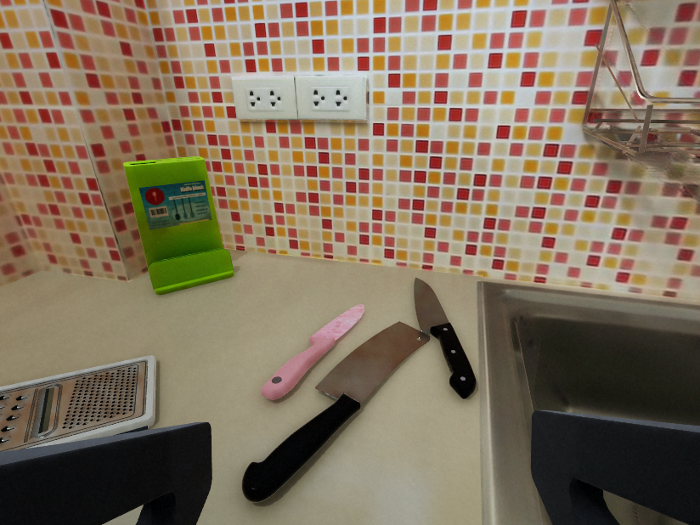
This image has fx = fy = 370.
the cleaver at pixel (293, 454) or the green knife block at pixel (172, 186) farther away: The green knife block
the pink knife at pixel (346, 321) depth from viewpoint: 53.5 cm
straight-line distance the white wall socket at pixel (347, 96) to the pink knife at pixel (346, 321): 36.3 cm
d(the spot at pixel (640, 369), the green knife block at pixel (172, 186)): 81.6 cm
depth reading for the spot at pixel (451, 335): 48.2 cm
